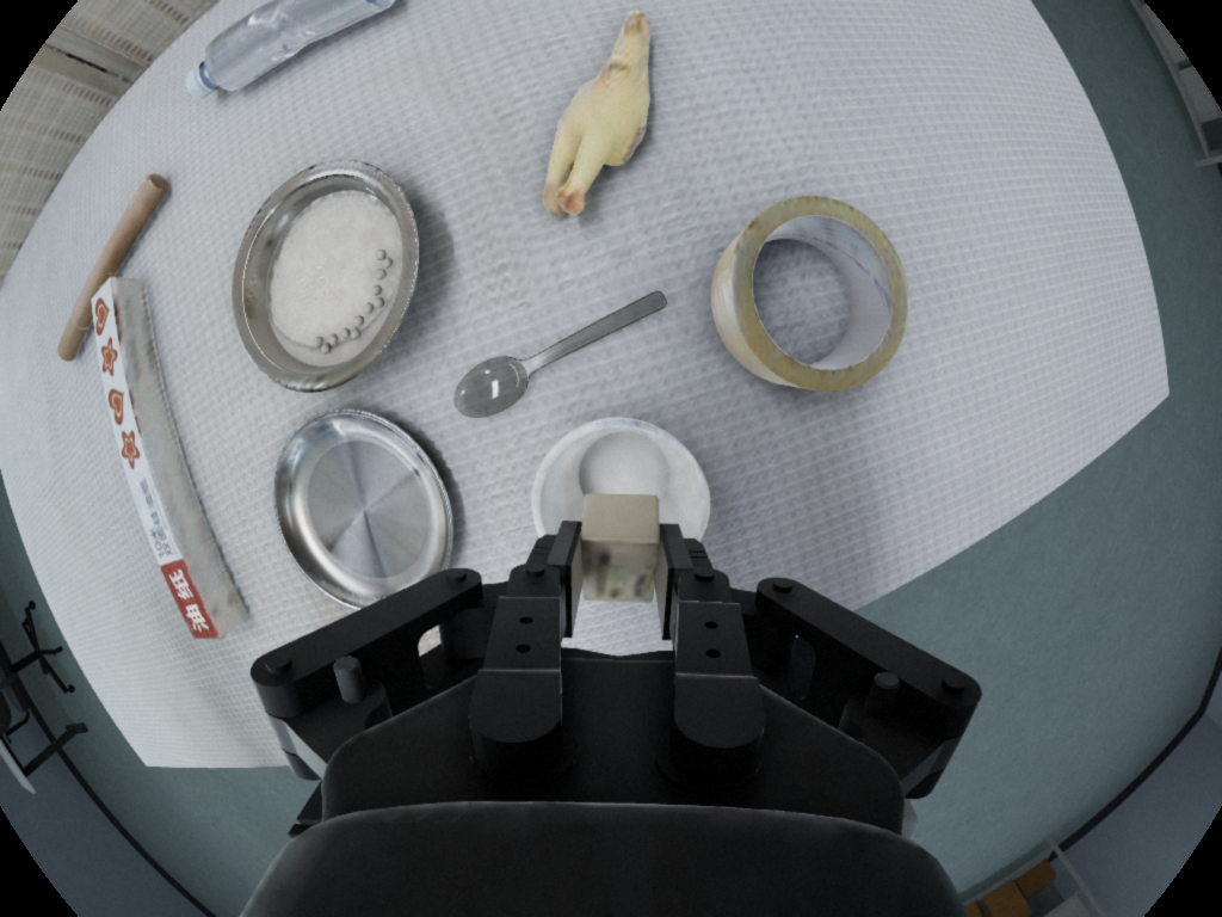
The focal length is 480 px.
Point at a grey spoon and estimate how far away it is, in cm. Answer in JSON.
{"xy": [493, 380], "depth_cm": 27.3}
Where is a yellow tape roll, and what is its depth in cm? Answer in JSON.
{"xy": [862, 253], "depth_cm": 21.9}
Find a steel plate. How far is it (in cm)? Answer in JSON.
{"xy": [355, 478], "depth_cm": 28.8}
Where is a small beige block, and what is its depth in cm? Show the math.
Pixel: (609, 566)
Edge pixels: (581, 547), (658, 548)
Span in pixels = √((658 - 581)² + (548 - 547)²) = 77 px
True span ≈ 2.3 cm
Depth = focal length · true span / span in pixels = 480 · 2.3 / 77 = 14.3 cm
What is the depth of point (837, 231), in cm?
21.7
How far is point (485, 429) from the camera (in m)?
0.281
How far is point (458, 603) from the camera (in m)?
0.100
